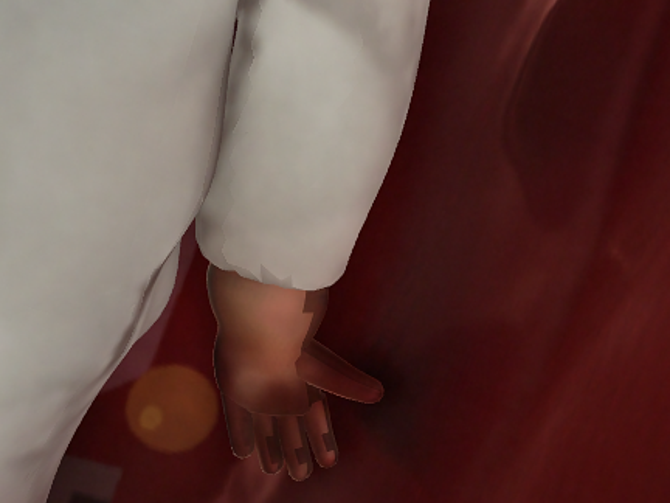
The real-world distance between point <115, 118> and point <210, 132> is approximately 1.0 inches.
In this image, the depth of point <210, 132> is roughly 5.1 inches.
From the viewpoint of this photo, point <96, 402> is 7.2 inches away.
